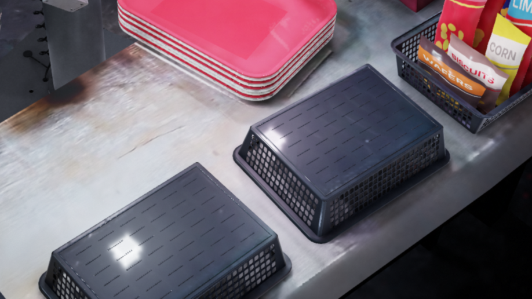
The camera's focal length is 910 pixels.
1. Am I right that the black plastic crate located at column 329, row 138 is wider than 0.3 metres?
yes
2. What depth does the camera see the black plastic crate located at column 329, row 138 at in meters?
1.84 metres
